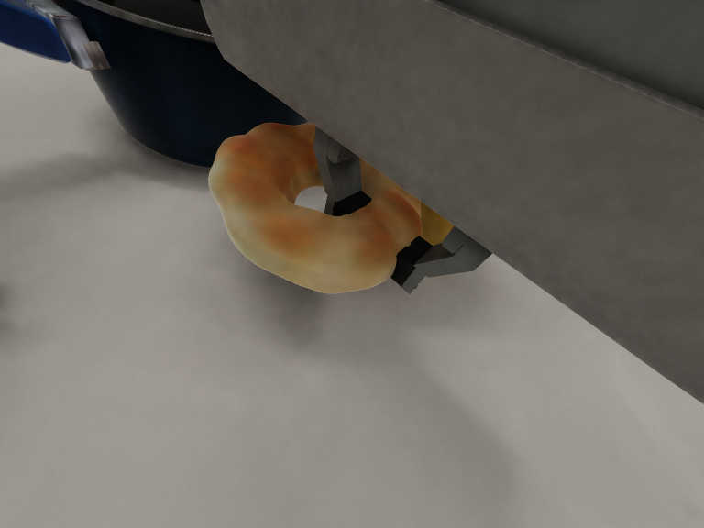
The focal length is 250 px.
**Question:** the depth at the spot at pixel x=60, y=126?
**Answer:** 187mm

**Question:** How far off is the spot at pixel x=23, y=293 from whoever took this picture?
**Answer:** 116mm

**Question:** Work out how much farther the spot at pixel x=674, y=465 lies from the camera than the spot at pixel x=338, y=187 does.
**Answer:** 36mm

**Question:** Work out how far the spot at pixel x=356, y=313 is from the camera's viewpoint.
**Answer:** 153mm

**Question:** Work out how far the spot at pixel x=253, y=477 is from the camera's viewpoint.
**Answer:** 98mm

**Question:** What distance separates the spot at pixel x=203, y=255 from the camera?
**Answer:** 151mm

